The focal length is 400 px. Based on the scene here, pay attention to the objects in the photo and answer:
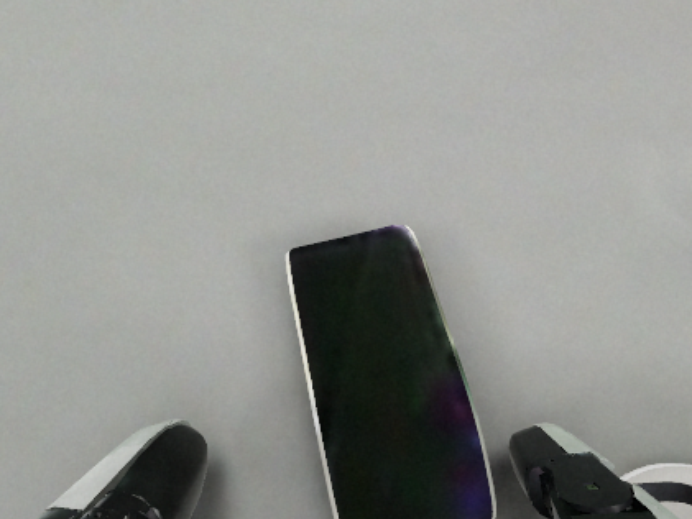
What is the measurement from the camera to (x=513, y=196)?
19.2 cm

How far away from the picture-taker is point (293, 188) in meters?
0.20

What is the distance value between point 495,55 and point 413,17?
0.05 metres

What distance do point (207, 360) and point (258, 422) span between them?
33 millimetres

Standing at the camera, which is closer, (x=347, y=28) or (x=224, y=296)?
(x=224, y=296)

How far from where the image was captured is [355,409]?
13.0 cm

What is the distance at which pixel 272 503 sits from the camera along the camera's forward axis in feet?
0.47

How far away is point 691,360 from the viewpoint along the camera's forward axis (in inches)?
6.34

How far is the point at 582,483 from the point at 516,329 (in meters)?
0.08

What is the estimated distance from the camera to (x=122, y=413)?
157 mm

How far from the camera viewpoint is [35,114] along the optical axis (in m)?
0.22

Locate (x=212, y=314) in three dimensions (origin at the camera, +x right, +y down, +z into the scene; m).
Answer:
(-0.057, 0.024, 0.172)

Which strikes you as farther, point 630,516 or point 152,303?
point 152,303

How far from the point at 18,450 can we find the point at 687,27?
389mm

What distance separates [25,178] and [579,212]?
267mm

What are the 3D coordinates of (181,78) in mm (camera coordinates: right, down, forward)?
(-89, -97, 224)

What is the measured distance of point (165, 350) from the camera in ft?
0.55

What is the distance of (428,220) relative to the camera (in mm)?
188

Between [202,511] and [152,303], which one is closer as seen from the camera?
[202,511]

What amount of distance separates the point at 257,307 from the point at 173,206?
0.07 meters

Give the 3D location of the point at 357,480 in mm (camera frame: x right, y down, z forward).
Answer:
(4, 69, 121)

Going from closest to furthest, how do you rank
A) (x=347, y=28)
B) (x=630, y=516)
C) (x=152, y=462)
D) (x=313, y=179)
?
1. (x=630, y=516)
2. (x=152, y=462)
3. (x=313, y=179)
4. (x=347, y=28)

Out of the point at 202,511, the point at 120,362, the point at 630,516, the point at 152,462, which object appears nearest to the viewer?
the point at 630,516
